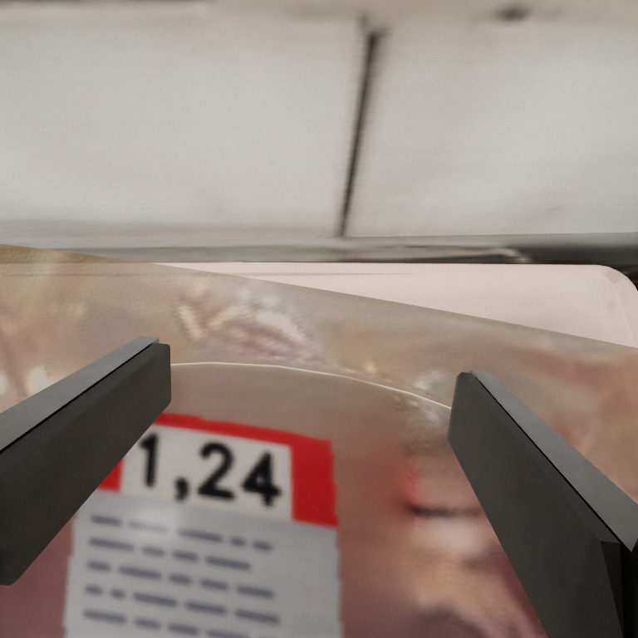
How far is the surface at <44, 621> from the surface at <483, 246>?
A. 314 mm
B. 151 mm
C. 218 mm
C
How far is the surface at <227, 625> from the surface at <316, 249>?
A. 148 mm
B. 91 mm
A
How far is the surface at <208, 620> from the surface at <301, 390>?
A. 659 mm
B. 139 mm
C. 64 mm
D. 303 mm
C
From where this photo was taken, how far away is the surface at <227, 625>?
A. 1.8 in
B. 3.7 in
B
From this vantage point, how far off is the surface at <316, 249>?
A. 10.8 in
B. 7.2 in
B
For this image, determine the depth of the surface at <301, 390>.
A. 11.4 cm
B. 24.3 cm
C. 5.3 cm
A
